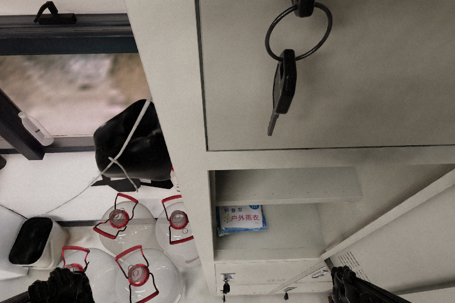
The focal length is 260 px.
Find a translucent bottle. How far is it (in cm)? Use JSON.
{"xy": [41, 135], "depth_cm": 131.7}
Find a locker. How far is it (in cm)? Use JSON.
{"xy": [226, 278], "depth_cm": 81.5}
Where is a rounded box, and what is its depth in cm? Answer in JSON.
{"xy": [36, 233], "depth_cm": 151.8}
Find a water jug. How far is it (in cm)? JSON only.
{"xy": [157, 293], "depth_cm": 95.7}
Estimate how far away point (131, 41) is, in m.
0.887
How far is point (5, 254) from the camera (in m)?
1.309
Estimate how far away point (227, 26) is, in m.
0.121
